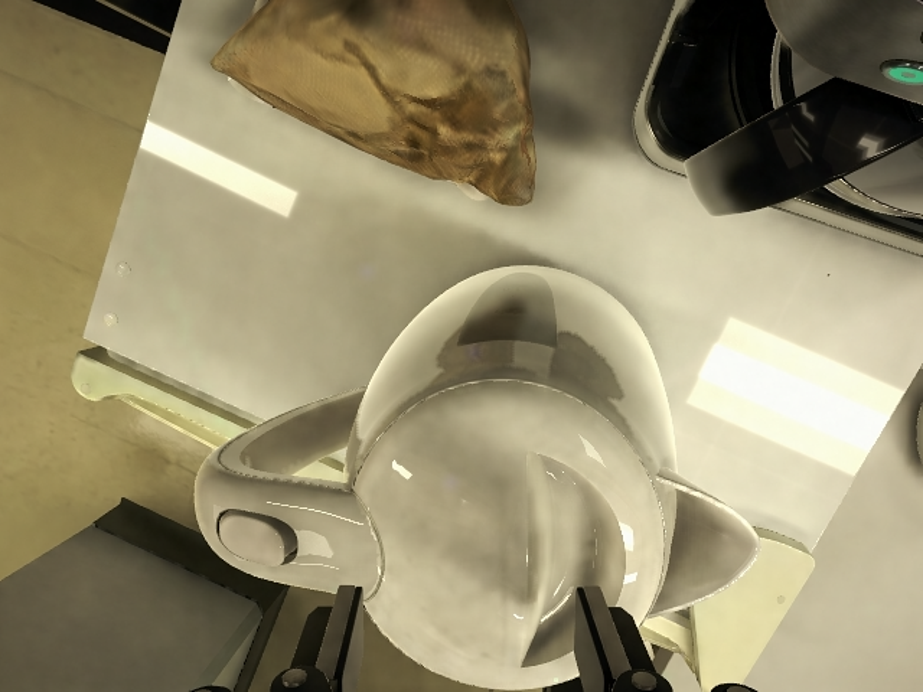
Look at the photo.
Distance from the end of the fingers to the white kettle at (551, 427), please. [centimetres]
approx 6 cm
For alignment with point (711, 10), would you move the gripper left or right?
Right, I think.
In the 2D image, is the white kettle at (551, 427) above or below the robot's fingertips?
In the 2D image, the white kettle at (551, 427) is above the robot's fingertips.
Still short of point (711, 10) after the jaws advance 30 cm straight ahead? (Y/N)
N
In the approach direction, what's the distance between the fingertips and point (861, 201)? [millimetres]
124 mm along the approach axis.
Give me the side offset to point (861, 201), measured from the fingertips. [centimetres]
Roughly 18 cm right.
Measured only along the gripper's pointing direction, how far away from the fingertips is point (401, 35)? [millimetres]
155 mm.
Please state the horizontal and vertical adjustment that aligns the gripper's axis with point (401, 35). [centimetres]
Move the gripper 3 cm left and 20 cm up.
